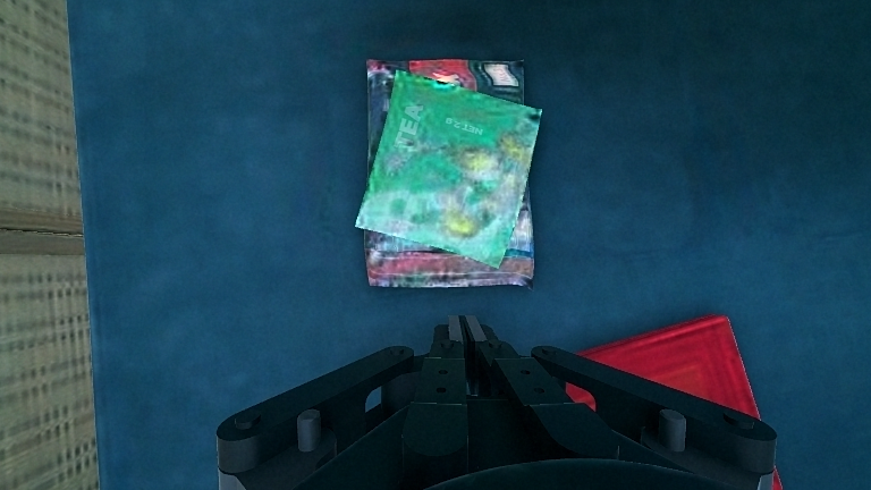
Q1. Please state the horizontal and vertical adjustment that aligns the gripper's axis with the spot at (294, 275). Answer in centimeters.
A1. left by 10.4, then up by 2.4

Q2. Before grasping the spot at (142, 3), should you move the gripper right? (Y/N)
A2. N

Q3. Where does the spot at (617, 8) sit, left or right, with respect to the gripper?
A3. right

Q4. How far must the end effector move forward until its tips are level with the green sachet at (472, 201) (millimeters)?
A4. 31

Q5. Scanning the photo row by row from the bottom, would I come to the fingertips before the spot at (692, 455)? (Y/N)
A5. N

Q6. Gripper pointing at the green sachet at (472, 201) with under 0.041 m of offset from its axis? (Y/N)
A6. N

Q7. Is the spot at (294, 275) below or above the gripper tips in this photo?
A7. above

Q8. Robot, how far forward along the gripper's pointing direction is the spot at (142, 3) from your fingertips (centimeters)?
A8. 7.3

